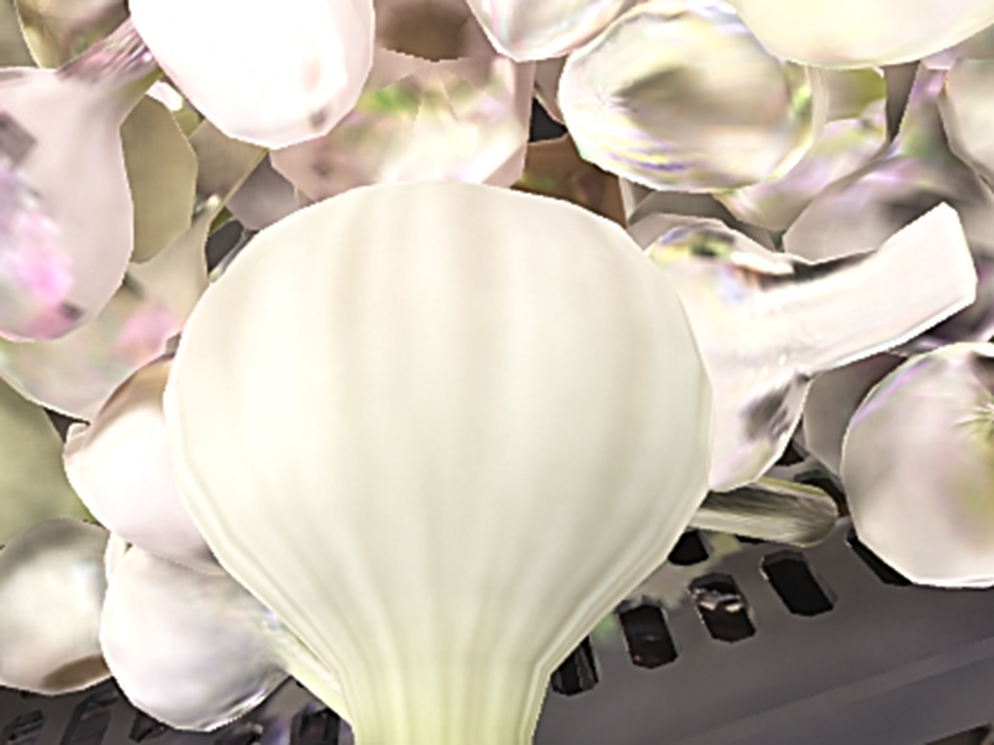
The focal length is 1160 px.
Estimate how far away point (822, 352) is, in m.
0.184
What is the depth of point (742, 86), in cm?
18.3
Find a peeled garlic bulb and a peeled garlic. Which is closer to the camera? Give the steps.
Peeled garlic bulb: pixel (442, 550), depth ≈ 10.4 cm
Peeled garlic: pixel (732, 102), depth ≈ 18.4 cm
Comparison: 10.4 < 18.4
Closer to the camera: peeled garlic bulb
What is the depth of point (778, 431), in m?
0.192
